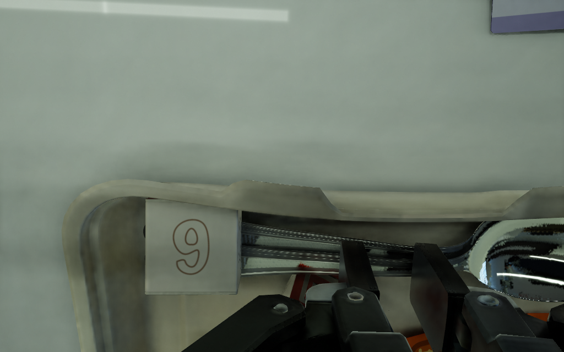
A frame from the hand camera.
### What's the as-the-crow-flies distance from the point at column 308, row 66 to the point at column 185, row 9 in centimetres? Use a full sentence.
The actual distance between the point at column 308, row 66 and the point at column 185, row 9 is close to 4.3 cm.

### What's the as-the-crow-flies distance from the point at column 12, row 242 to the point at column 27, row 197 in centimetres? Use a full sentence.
The actual distance between the point at column 12, row 242 and the point at column 27, row 197 is close to 2.2 cm.

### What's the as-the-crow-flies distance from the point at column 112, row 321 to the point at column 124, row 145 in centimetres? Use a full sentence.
The actual distance between the point at column 112, row 321 and the point at column 124, row 145 is close to 6.5 cm.

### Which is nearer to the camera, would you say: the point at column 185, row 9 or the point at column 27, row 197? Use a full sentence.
For the point at column 185, row 9 versus the point at column 27, row 197, closer to the camera is the point at column 185, row 9.

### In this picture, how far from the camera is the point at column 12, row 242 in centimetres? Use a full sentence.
By my estimate, the point at column 12, row 242 is 19.7 cm from the camera.

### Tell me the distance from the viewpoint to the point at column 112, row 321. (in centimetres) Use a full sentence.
The camera is separated from the point at column 112, row 321 by 18.8 cm.

